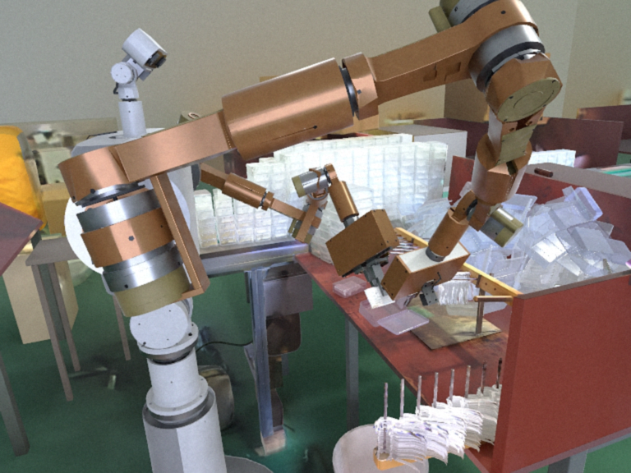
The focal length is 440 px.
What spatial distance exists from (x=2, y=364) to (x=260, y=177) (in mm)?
1304

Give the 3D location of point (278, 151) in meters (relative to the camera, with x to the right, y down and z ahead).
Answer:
(-0.146, -0.339, 1.762)

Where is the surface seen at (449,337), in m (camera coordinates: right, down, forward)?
(0.313, 0.236, 1.037)

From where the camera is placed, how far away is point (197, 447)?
0.973 metres

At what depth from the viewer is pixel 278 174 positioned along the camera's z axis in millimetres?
1514

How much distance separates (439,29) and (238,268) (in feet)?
3.987

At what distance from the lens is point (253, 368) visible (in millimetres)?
1885

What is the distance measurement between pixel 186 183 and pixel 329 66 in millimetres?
462

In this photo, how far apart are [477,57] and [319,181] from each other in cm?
58.1

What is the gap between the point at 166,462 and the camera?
0.968m

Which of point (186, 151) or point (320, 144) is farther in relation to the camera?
point (320, 144)

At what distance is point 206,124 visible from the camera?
41.9cm

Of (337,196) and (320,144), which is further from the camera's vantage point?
(320,144)

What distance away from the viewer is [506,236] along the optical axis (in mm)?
670

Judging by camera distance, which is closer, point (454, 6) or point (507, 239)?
point (454, 6)

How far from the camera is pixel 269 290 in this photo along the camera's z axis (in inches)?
67.82

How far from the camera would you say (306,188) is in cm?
96.7

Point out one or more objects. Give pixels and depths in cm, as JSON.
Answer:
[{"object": "white strips", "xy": [400, 439], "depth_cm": 68.0}]
